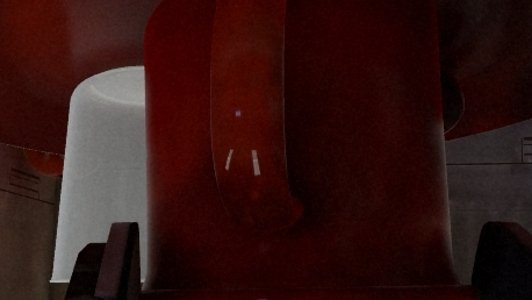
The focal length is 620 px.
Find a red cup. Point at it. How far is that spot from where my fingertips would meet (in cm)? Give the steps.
Where the fingertips would meet: at (296, 235), depth ≈ 16.9 cm
Red cup: at (264, 83), depth ≈ 10.5 cm
Forward = object depth − fingertip depth = 10.5 − 16.9 = -6.4 cm
Right of the fingertips ≈ -1.8 cm
Down from the fingertips ≈ -2.7 cm
Total distance = √(forward² + right² + down²) = √((-6.4)² + (-1.8)² + (-2.7)²) = 7.2 cm
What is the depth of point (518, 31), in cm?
20.8
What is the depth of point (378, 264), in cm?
13.2
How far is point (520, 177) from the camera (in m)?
0.33
